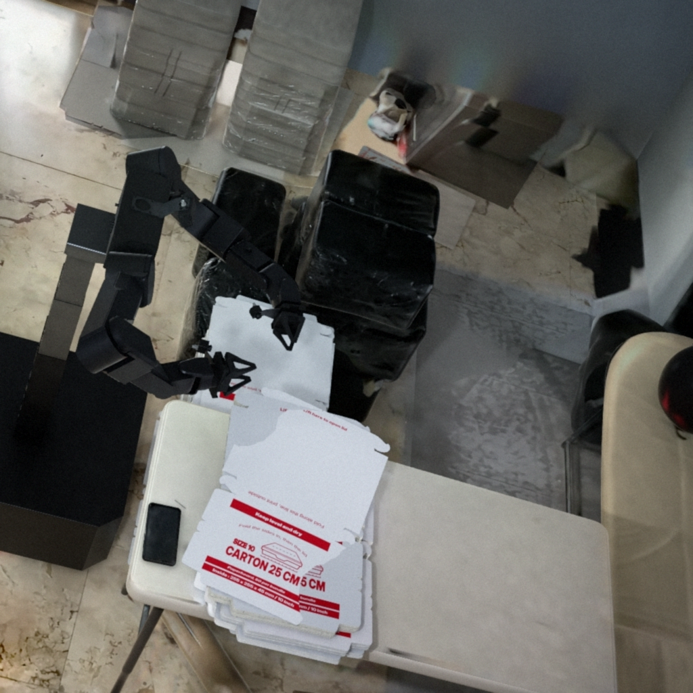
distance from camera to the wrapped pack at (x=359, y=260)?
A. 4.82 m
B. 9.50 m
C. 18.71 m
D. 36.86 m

A.

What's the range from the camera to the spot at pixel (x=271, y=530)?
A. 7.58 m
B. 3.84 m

B.

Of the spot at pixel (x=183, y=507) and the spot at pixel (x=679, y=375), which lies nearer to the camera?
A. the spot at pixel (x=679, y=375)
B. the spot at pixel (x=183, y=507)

B.

